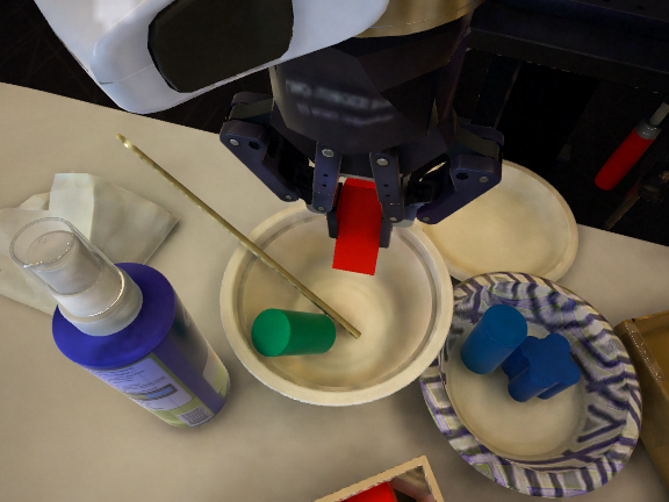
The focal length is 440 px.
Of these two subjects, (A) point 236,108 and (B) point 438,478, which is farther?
(B) point 438,478

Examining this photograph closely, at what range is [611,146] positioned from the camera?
151.1cm

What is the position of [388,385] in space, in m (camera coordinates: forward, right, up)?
(0.259, 0.033, -0.080)

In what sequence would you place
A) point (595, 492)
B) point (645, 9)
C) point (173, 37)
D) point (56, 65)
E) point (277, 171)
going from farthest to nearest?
point (56, 65)
point (645, 9)
point (595, 492)
point (277, 171)
point (173, 37)

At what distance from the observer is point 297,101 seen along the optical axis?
0.493 ft

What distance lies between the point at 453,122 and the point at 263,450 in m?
0.239

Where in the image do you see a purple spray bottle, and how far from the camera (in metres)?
[162,355], 0.204 metres

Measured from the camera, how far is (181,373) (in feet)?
0.756

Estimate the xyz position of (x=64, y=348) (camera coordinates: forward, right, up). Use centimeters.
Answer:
(19.0, -11.1, -4.0)

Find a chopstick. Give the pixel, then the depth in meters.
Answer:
(299,284), 0.315 meters

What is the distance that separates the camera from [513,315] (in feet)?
0.912

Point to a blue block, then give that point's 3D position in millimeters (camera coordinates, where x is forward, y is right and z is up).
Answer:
(484, 353), at (287, 101, -69)

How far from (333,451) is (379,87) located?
24.6cm

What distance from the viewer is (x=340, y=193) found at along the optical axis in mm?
267

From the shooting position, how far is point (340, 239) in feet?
0.949

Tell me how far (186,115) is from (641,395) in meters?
1.576

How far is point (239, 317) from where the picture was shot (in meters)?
0.292

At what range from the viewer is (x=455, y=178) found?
0.200 metres

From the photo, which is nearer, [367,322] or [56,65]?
[367,322]

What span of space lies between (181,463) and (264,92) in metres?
1.534
